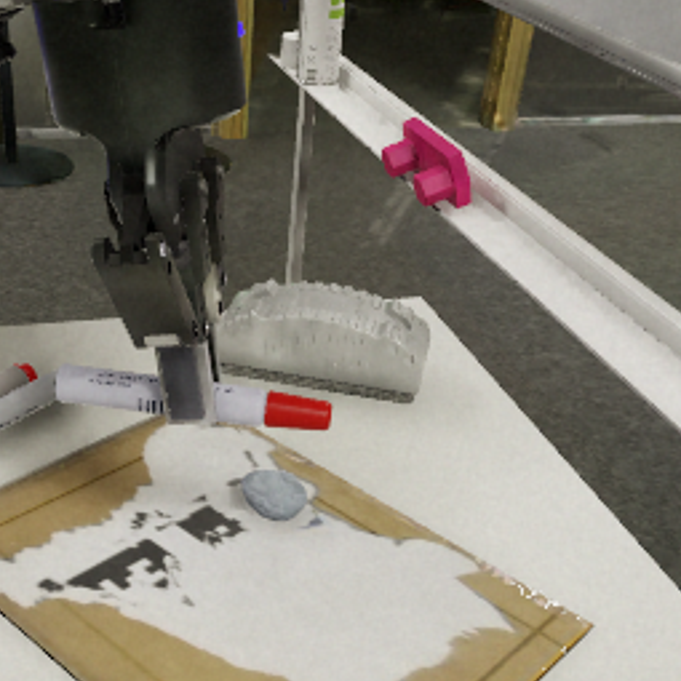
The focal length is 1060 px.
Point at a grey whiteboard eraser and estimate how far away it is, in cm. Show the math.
Pixel: (308, 321)
Edges: (314, 389), (332, 283)
Apparent size = √((332 - 314)² + (389 - 283)²) = 108 px
True size ≈ 7.3 cm
Distance from the camera = focal length · true size / apparent size = 1060 · 7.3 / 108 = 71.6 cm
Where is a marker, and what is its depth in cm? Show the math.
Pixel: (113, 391)
Edges: (56, 381), (162, 395)
Apparent size = √((162 - 56)² + (395 - 381)²) = 107 px
True size ≈ 4.7 cm
Distance from the camera = focal length · true size / apparent size = 1060 · 4.7 / 107 = 46.6 cm
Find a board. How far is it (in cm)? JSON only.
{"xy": [196, 620], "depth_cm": 51.1}
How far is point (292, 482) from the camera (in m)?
0.577
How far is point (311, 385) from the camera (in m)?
0.705
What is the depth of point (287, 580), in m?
0.540
